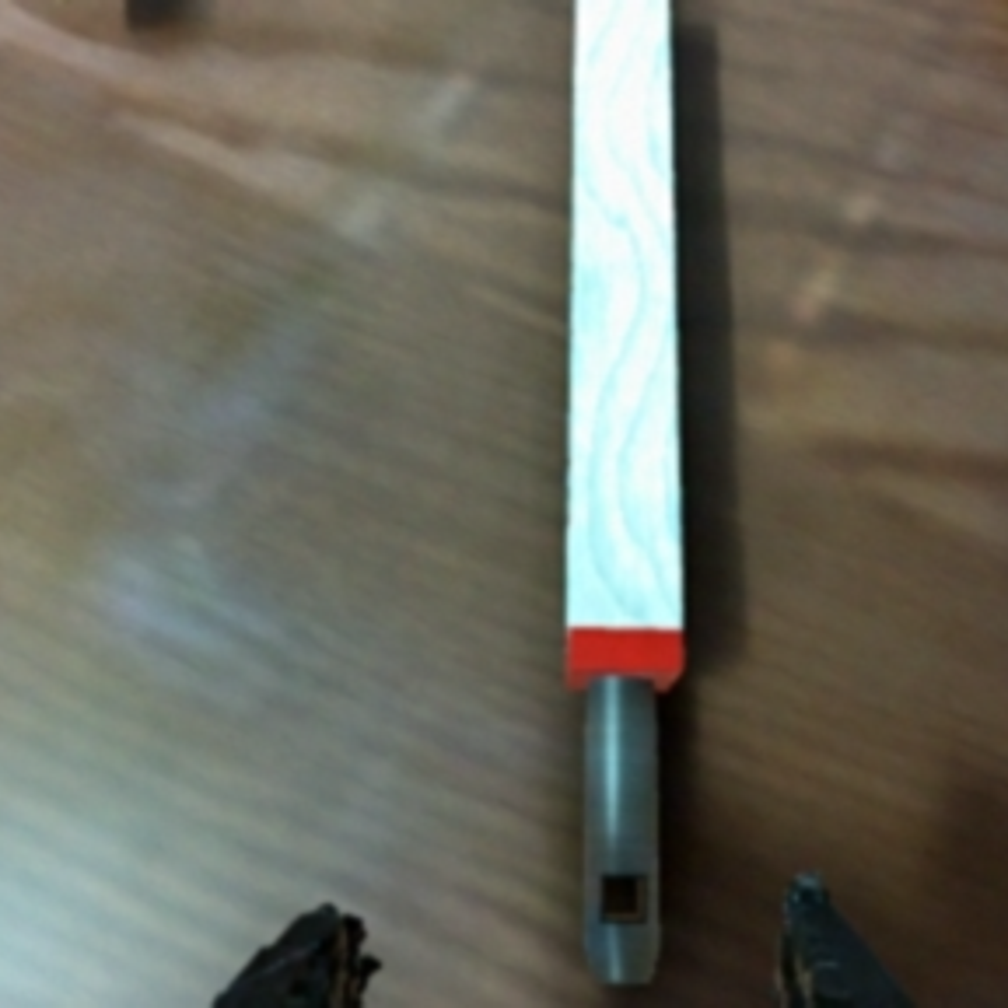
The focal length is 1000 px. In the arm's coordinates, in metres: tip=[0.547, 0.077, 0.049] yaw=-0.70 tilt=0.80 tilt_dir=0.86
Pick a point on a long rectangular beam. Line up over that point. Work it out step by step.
Long rectangular beam: at (610, 659)
Spot straight below the gripper: (564, 911)
Gap right in the image ≈ 0.006 m
Gap up in the image ≈ 0.034 m
Image right, in the arm's axes = (cos(yaw), sin(yaw)) = (cos(-0.70), sin(-0.70)) = (0.765, -0.644)
Image up, in the arm's axes = (-sin(yaw), cos(yaw)) = (0.644, 0.765)
Move = gap right * image right + gap up * image up = 0.006 * (0.765, -0.644) + 0.034 * (0.644, 0.765) = (0.026, 0.022) m
Goal = tip + move = (0.547, 0.077) + (0.026, 0.022) = (0.573, 0.099) m
Length of the move = sqrt(0.026^2 + 0.022^2) = 0.034 m
Lined up before moving (within 0.02 m)? 0.034 >= 0.02, so no
